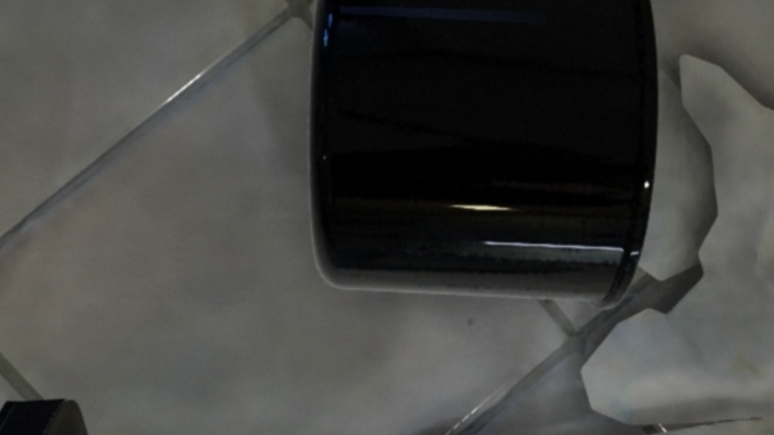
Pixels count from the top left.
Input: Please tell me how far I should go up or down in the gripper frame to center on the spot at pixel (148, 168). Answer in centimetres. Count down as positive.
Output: +2.3
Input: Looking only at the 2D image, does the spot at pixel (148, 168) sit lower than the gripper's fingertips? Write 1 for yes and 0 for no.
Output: 0
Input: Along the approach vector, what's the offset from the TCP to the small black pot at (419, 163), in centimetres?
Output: 4.7
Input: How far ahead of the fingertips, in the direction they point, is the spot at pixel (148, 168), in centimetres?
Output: 10.2
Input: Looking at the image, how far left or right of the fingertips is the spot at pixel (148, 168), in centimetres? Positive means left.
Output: +7.4
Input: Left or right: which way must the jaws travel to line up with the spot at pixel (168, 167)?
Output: left
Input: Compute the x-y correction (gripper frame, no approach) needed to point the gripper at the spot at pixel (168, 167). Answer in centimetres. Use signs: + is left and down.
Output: [+7.0, +2.3]
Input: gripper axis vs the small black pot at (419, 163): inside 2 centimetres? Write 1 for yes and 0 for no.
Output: 1
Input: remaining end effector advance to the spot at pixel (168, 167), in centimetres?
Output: 10.3
